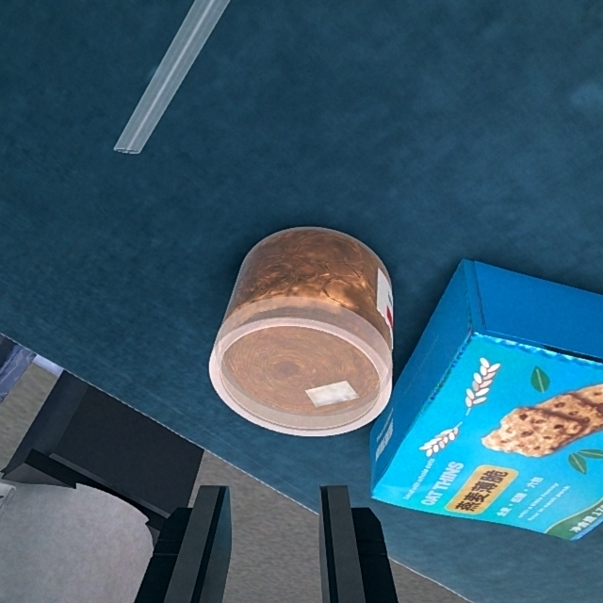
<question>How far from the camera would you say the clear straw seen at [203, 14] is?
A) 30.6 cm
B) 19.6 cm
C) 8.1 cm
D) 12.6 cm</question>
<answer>B)</answer>
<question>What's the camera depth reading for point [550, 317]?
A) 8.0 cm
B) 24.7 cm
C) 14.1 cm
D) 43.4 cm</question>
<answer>B)</answer>
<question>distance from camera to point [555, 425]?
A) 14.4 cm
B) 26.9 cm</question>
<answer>B)</answer>
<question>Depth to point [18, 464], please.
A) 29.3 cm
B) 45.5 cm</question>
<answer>B)</answer>
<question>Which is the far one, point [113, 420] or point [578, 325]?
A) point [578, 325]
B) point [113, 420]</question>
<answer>B)</answer>
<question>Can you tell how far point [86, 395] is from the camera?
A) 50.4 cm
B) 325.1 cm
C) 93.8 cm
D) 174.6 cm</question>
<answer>A)</answer>
